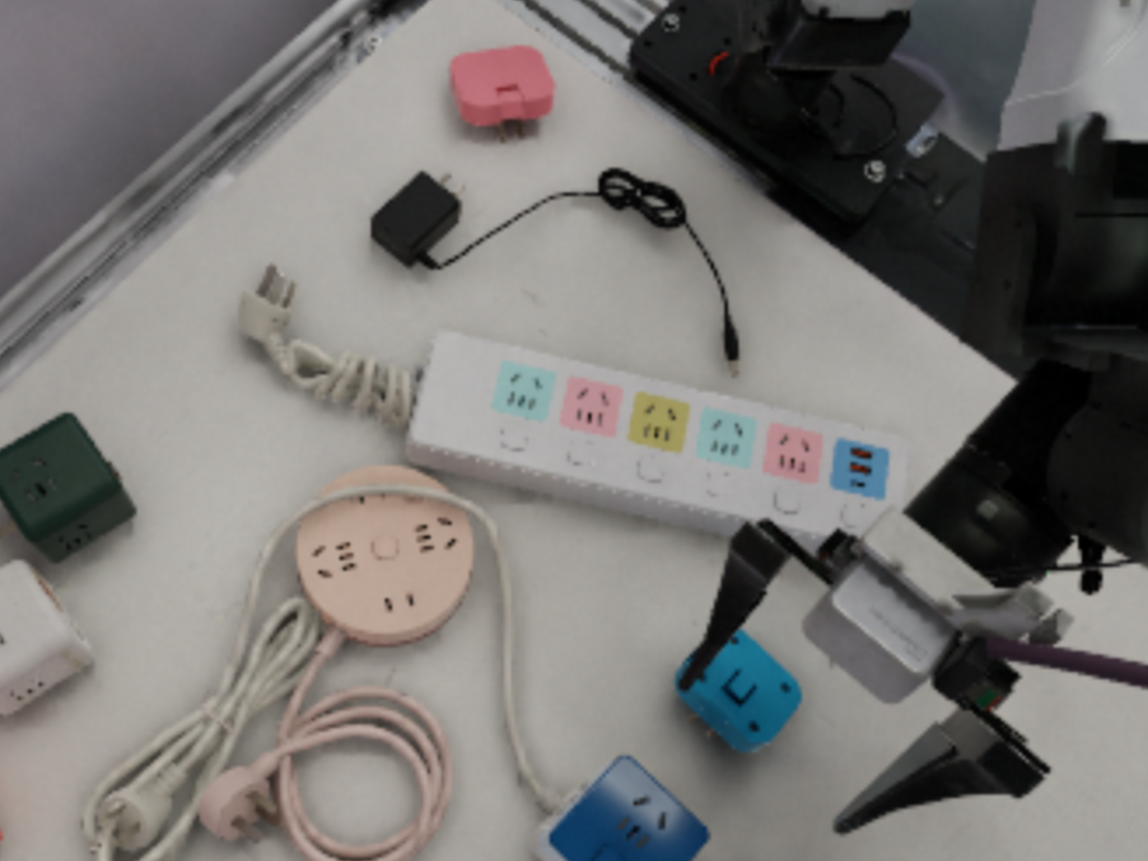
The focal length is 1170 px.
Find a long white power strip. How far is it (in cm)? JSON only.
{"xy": [460, 400], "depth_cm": 70.2}
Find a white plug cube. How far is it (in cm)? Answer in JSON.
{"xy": [36, 642], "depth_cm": 60.9}
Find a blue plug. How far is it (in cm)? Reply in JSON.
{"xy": [631, 817], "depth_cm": 57.7}
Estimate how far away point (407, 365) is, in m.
0.739
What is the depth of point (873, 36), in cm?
66.9
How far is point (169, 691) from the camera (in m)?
0.665
